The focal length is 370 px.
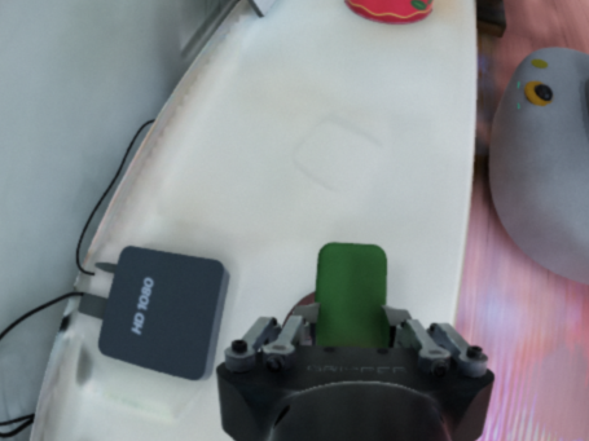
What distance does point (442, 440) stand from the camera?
66 millimetres

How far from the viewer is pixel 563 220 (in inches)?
20.06

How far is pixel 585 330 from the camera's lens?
0.630 meters

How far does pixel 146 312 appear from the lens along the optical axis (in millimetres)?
286

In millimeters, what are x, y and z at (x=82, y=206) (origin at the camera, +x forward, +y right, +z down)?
(378, -243, -15)

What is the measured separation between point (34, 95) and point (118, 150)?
15.2 centimetres

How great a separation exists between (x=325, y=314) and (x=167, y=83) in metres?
0.412

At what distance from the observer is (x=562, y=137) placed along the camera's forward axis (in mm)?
530

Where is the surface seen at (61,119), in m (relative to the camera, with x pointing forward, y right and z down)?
(0.316, -0.237, -0.098)

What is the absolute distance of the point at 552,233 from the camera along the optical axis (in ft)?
1.778

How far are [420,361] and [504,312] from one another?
70.9 cm

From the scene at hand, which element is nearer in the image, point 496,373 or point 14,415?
point 14,415

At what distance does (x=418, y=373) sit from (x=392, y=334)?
0.177 ft

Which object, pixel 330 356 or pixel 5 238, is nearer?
pixel 330 356

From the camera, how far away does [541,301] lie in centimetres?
67.4

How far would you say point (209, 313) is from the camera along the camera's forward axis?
11.07 inches

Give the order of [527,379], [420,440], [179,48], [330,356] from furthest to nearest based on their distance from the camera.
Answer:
[527,379] → [179,48] → [330,356] → [420,440]

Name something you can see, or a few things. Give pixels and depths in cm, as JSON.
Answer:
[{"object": "small black box", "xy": [157, 317], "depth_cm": 28.3}]
